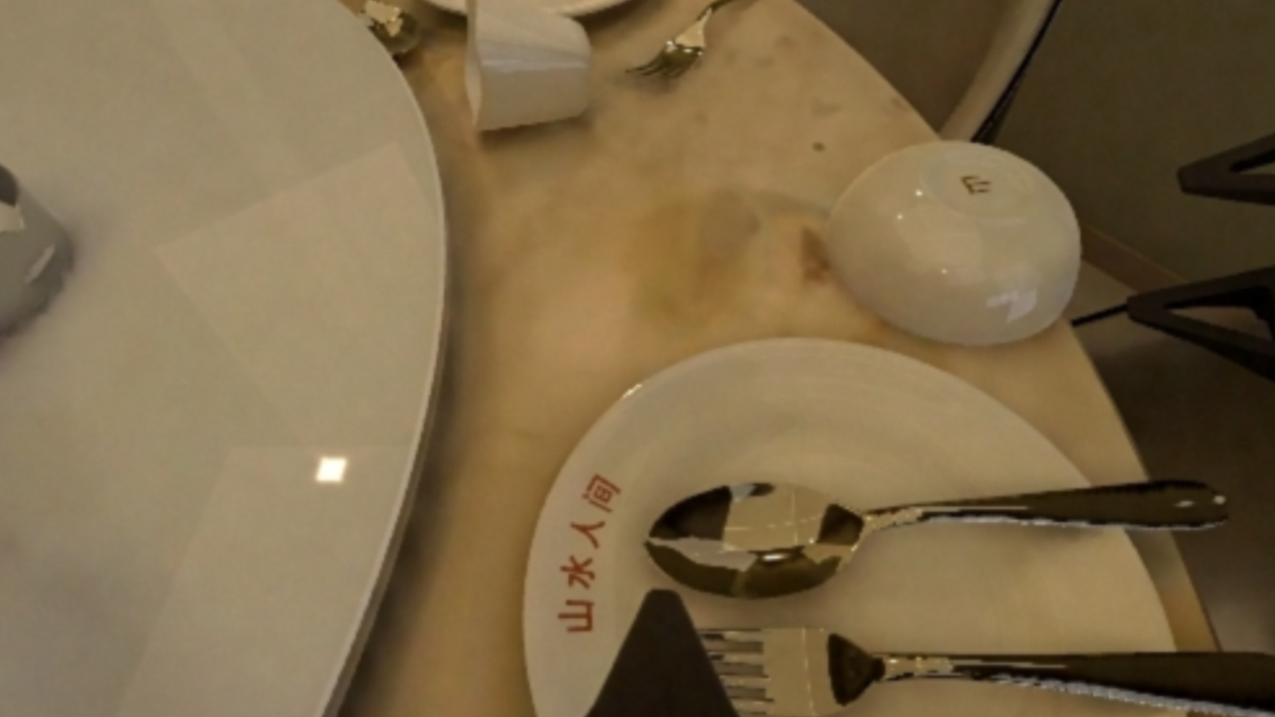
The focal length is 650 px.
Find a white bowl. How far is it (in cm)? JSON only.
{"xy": [1001, 245], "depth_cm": 27.7}
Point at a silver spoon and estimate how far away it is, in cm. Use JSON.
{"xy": [738, 557], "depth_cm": 23.0}
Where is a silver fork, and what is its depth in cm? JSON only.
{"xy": [790, 653], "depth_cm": 21.0}
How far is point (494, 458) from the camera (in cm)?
26.6
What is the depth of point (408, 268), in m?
0.29
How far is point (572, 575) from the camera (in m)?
0.22
